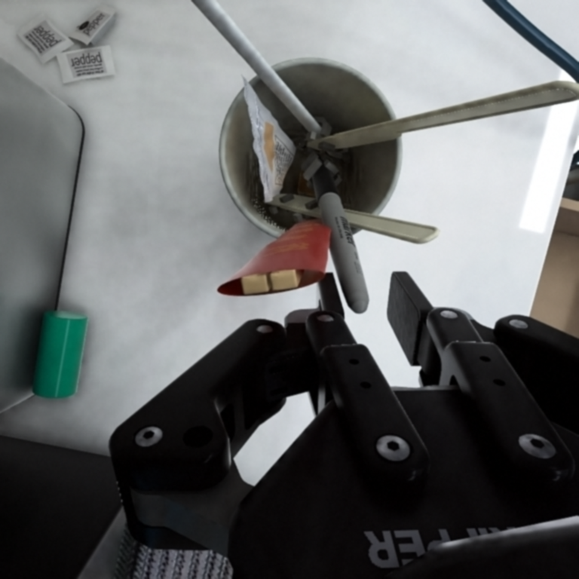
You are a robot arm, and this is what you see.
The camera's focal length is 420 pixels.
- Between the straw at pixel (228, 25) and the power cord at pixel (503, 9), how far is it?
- approximately 0.191 metres
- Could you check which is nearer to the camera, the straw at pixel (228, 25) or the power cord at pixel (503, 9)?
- the straw
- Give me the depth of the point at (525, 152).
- approximately 0.323 metres
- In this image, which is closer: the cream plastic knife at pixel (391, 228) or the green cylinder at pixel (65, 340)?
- the cream plastic knife
